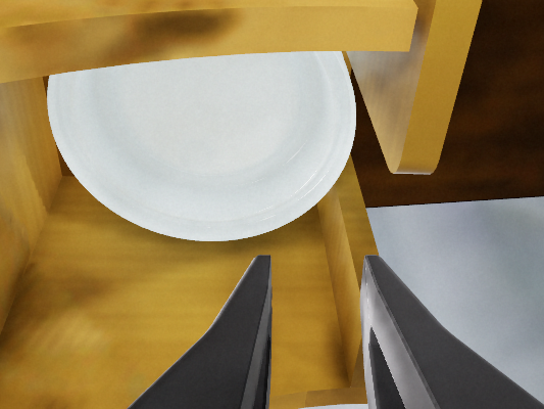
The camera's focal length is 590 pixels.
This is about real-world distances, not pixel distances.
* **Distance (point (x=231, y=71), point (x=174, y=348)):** 86mm
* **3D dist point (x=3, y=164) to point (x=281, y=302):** 95mm
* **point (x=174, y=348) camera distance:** 176mm
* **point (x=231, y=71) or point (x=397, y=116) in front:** point (x=397, y=116)
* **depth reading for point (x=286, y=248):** 213mm
